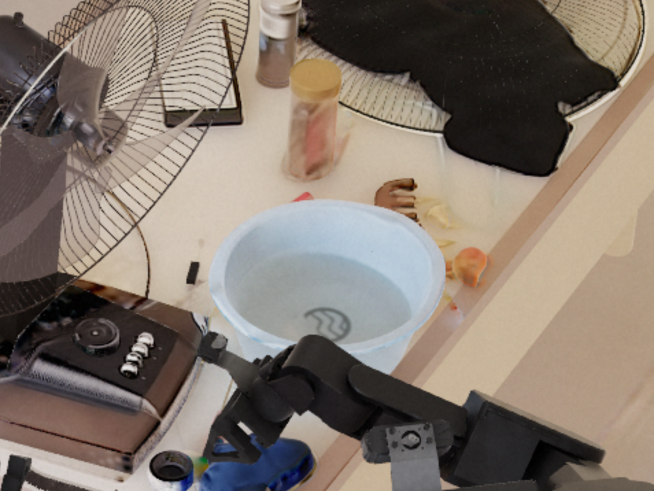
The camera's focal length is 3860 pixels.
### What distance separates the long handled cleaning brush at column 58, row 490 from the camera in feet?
Around 14.8 ft.

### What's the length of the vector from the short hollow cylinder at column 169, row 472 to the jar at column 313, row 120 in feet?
Around 1.9 ft.

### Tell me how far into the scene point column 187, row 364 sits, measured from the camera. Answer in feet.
Around 15.2 ft.

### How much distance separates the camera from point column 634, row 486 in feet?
Around 13.3 ft.

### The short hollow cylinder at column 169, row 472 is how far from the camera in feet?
Around 14.9 ft.

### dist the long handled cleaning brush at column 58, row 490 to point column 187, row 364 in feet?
Around 0.8 ft.

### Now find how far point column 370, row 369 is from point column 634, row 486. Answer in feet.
Around 1.4 ft.

